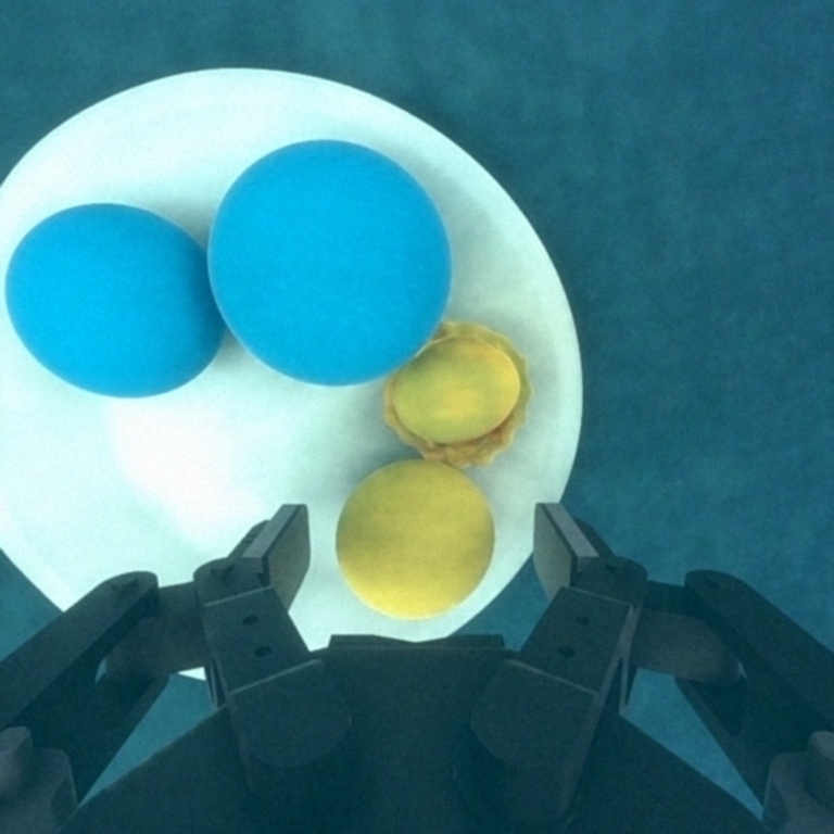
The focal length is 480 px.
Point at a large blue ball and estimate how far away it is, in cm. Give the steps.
Position in the image: (283, 273)
Endpoints: (241, 174), (418, 351)
Apparent size = √((418 - 241)² + (351 - 174)²) = 250 px
Real size ≈ 5.6 cm
Distance = focal length × real size / apparent size = 480 × 5.6 / 250 = 10.8 cm
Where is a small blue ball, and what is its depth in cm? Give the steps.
Position in the image: (123, 313)
Endpoints: (85, 204), (139, 398)
Apparent size = √((139 - 85)² + (398 - 204)²) = 201 px
Real size ≈ 4.7 cm
Distance = focal length × real size / apparent size = 480 × 4.7 / 201 = 11.2 cm
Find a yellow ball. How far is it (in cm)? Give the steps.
Position in the image: (433, 560)
Endpoints: (335, 539), (494, 539)
Apparent size = 494 - 335 = 159 px
Real size ≈ 4.7 cm
Distance = focal length × real size / apparent size = 480 × 4.7 / 159 = 14.2 cm
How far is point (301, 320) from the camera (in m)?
0.105
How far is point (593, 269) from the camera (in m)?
0.170
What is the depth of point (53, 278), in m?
0.105
